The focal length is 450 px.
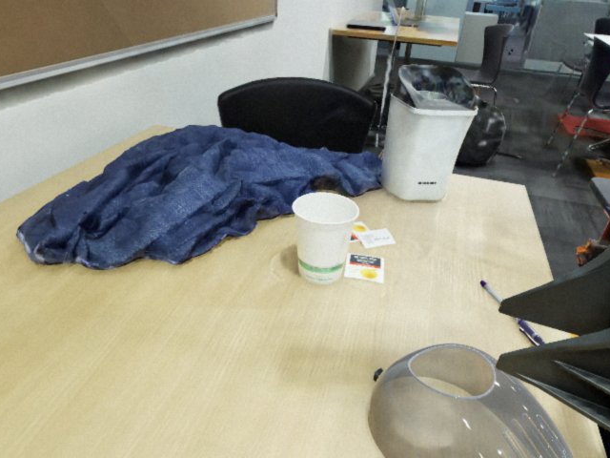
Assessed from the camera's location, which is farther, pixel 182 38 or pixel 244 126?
pixel 244 126

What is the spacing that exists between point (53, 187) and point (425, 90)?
2.382ft

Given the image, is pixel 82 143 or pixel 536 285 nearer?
pixel 536 285

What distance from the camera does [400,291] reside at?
24.69 inches

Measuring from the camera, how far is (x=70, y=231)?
24.15 inches

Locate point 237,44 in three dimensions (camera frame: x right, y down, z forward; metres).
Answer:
(-0.245, -0.672, 1.622)

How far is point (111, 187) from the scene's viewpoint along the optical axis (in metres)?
0.708

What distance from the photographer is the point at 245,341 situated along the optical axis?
0.527 meters

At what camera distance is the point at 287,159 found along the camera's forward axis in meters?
0.852

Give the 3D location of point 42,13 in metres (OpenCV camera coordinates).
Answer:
(-0.480, -0.393, 0.809)

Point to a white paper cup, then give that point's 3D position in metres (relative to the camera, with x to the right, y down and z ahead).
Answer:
(332, 220), at (0.039, -0.012, 0.651)

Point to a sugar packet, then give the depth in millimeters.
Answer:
(379, 235), 742 millimeters

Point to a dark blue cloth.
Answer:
(220, 176)

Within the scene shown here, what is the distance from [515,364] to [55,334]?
0.482 m

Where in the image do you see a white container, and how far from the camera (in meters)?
[425,99], 0.800 meters

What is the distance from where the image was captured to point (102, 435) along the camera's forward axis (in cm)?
41.3

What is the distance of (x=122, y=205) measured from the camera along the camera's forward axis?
663 mm

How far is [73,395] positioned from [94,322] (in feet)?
0.348

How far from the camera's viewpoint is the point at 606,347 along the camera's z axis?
0.901 ft

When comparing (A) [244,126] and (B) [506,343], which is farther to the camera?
(A) [244,126]

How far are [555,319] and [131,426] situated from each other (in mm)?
393

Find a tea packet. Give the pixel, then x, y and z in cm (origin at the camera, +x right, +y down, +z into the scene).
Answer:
(375,272), at (10.3, 6.4, 65.8)
